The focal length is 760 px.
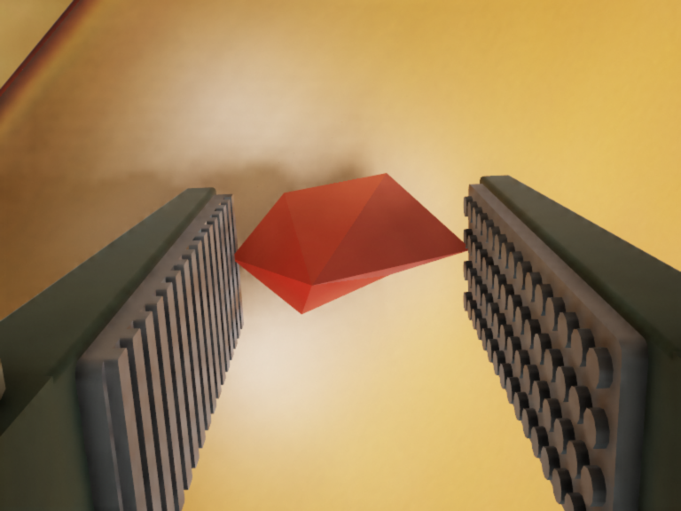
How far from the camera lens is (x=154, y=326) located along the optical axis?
69mm

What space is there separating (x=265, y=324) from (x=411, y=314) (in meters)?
0.034

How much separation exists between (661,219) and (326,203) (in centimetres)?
11.2

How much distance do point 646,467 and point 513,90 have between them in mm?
135

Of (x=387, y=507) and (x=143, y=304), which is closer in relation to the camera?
(x=143, y=304)

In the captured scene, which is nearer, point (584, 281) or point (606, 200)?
point (584, 281)

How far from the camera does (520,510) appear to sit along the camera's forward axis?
19.1cm

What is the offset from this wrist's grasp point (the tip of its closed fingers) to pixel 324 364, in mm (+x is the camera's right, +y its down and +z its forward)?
(-5, 25, 53)

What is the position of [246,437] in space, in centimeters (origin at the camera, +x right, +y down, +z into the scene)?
(-2.1, 4.1, 17.2)

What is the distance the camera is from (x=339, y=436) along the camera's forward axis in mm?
178

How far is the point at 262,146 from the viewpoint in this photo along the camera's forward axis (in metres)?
0.167

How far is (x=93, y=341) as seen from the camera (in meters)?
0.060

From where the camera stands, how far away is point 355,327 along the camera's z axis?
176 millimetres

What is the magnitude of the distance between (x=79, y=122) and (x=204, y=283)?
81 millimetres

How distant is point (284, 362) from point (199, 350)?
8.6cm

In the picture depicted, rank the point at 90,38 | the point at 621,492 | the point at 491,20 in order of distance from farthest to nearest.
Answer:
the point at 491,20
the point at 90,38
the point at 621,492

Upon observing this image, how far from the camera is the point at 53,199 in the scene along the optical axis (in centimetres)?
15.7

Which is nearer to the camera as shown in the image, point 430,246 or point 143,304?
point 143,304

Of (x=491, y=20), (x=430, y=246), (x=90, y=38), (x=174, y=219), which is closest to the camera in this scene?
(x=174, y=219)

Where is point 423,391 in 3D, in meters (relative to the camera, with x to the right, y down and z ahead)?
(0.020, 0.032, 0.182)

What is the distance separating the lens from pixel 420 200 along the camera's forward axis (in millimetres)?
176

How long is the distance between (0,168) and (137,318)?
4.16 inches

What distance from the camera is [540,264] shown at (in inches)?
3.06

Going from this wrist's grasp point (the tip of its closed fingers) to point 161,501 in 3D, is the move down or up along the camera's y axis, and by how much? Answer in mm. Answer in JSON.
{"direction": "down", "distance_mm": 22}

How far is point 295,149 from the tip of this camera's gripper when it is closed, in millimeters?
54

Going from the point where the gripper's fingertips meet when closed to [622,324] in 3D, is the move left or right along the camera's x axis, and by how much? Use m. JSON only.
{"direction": "right", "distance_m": 0.020}

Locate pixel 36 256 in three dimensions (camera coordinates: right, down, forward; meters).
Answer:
(-0.063, 0.000, 0.158)
